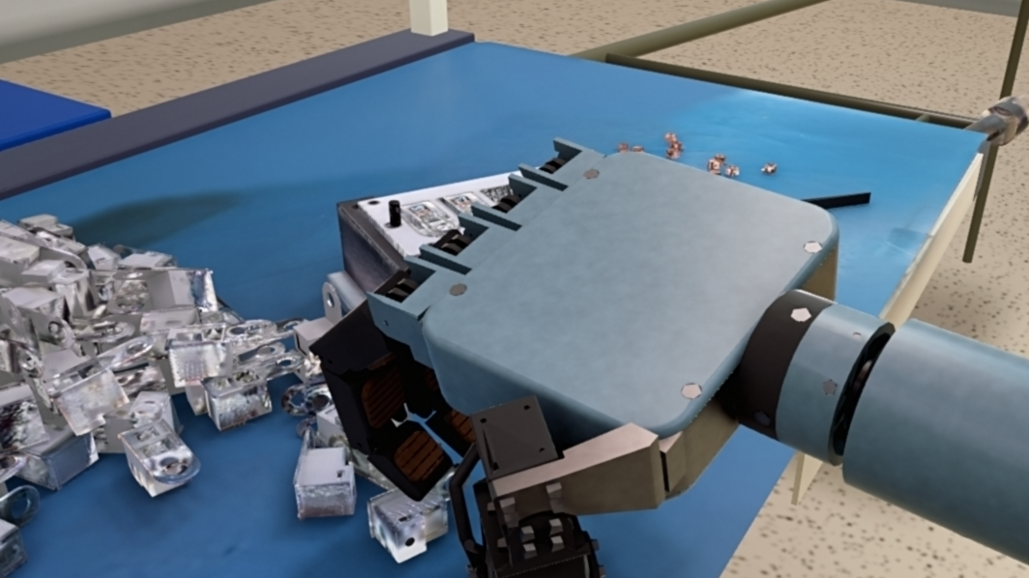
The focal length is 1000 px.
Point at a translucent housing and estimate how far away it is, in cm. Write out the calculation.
Position in the image: (84, 398)
Opposite edges: (95, 356), (119, 406)
Apparent size = √((119 − 95)² + (406 − 356)²) = 55 px
Physical size ≈ 2.5 cm
Distance from the camera = focal length × physical size / apparent size = 1000 × 2.5 / 55 = 45.5 cm
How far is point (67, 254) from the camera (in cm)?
47.3
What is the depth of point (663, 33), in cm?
122.3
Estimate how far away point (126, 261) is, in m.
0.552
